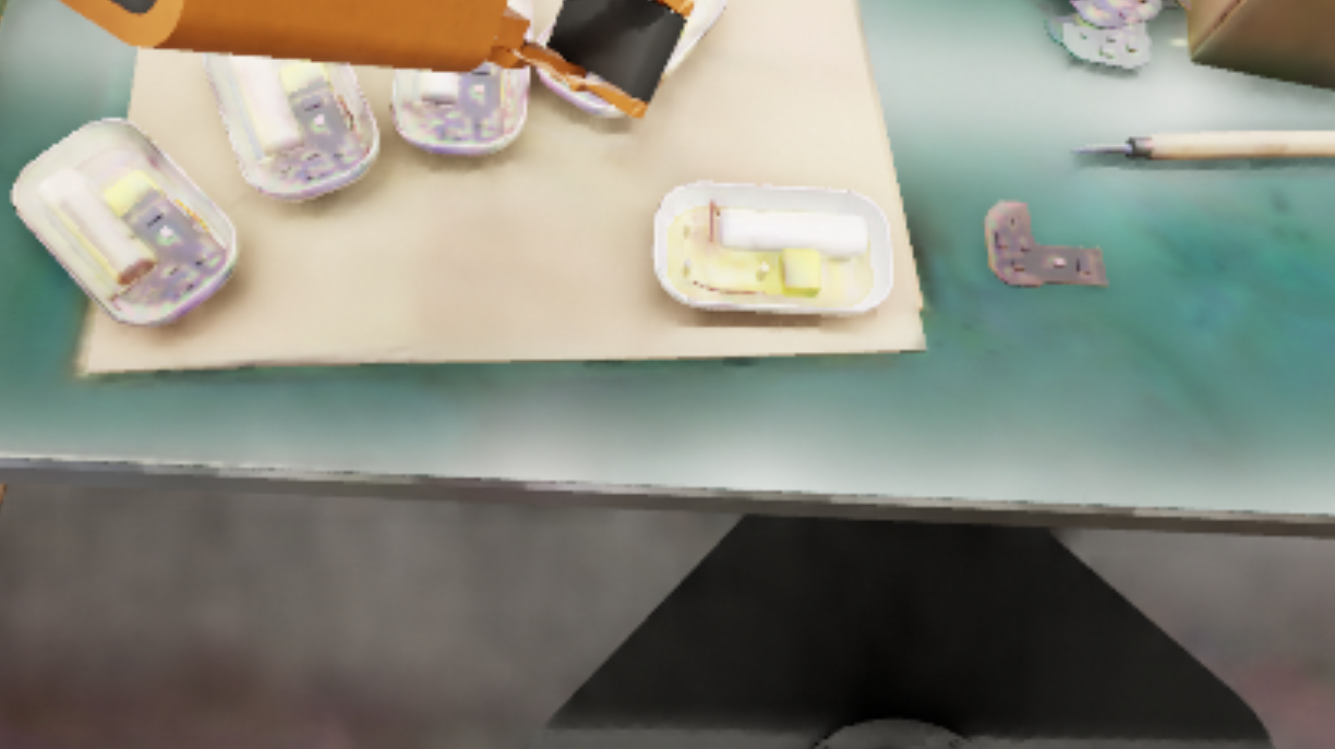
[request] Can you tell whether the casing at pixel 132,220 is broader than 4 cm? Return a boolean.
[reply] True
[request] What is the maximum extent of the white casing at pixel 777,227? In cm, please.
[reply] 8.8
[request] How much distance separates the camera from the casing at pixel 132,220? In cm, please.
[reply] 30.4
